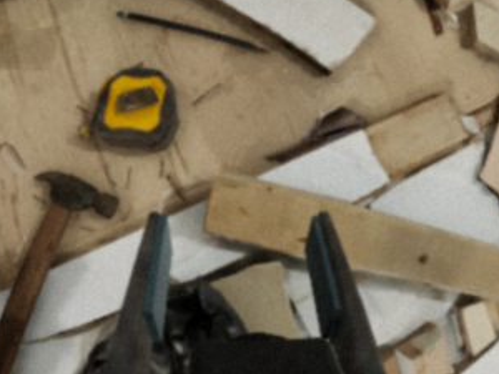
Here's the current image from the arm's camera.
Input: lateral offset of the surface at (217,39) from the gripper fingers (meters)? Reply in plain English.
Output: Something like 0.013 meters left.
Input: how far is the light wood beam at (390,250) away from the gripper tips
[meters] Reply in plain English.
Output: 0.206 meters from the fingertips.
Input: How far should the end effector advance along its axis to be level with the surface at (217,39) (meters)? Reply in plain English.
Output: About 0.286 meters, forward only.
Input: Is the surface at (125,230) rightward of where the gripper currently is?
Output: No.
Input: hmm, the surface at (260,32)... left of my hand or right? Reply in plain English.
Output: Right.
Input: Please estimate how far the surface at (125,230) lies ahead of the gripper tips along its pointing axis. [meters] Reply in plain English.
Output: 0.143 meters in the pointing direction.
